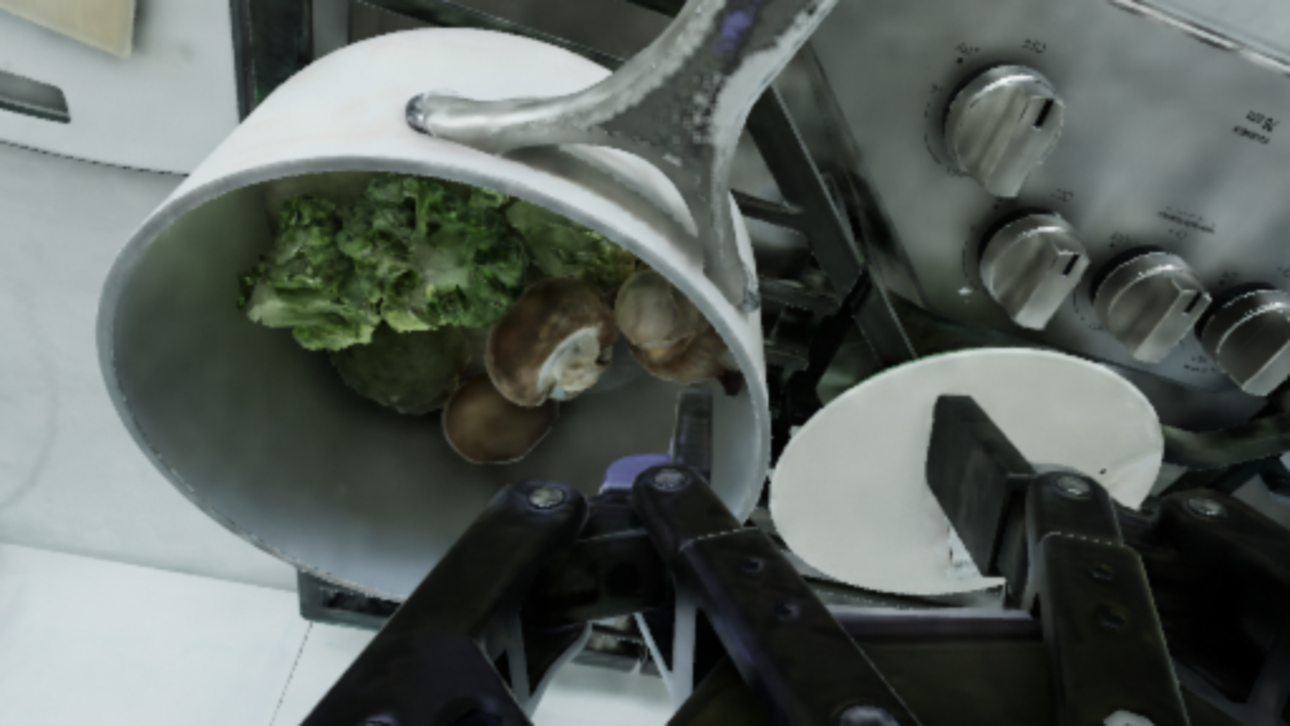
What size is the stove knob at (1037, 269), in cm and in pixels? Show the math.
True size ≈ 3.9 cm
Edge pixels: (1000, 231), (1065, 297)
Size in the image = √((1065 − 1000)² + (297 − 231)²) = 93 px
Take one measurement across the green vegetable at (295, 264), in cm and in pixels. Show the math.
True size ≈ 5.2 cm
Edge pixels: (280, 206), (317, 347)
Size in the image = √((317 − 280)² + (347 − 206)²) = 146 px
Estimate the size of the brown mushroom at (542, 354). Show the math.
True size ≈ 5.5 cm
Edge pixels: (505, 395), (602, 291)
Size in the image = √((602 − 505)² + (395 − 291)²) = 142 px
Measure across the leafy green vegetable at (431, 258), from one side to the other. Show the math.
True size ≈ 5.3 cm
Edge pixels: (398, 330), (460, 199)
Size in the image = √((460 − 398)² + (330 − 199)²) = 145 px
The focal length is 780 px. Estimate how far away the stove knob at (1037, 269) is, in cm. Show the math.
Depth = focal length × true size / size in the image = 780 × 3.9 / 93 = 32.7 cm
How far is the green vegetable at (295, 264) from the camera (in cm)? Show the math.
Depth = focal length × true size / size in the image = 780 × 5.2 / 146 = 27.8 cm
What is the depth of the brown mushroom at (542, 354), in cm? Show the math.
Depth = focal length × true size / size in the image = 780 × 5.5 / 142 = 30.2 cm
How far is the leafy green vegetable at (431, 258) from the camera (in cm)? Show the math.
Depth = focal length × true size / size in the image = 780 × 5.3 / 145 = 28.5 cm
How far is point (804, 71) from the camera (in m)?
0.332
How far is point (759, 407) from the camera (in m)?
0.229
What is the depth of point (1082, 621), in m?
0.090
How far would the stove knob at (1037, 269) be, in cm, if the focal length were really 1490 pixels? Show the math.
Depth = focal length × true size / size in the image = 1490 × 3.9 / 93 = 62.5 cm
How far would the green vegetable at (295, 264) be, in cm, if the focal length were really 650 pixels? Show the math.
Depth = focal length × true size / size in the image = 650 × 5.2 / 146 = 23.2 cm
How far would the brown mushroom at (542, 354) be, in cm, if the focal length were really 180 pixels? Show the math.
Depth = focal length × true size / size in the image = 180 × 5.5 / 142 = 7.0 cm
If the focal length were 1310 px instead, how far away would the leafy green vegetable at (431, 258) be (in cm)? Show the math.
Depth = focal length × true size / size in the image = 1310 × 5.3 / 145 = 47.9 cm
